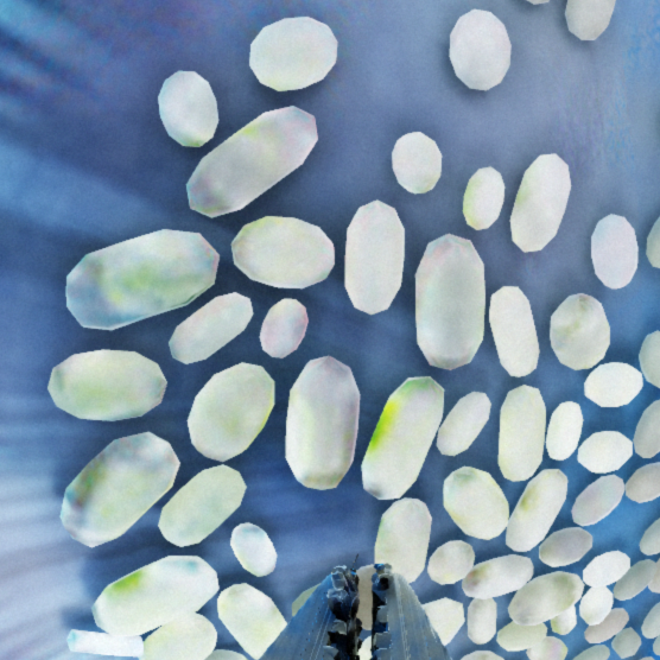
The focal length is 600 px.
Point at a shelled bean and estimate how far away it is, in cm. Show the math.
Location: (446, 285)
Edge pixels: (450, 234), (450, 370)
Size in the image = 370 - 234 = 136 px
Physical size ≈ 2.1 cm
Depth = focal length × physical size / size in the image = 600 × 2.1 / 136 = 9.3 cm
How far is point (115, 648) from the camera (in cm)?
8.7
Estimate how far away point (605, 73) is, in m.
0.09
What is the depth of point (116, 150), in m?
0.07
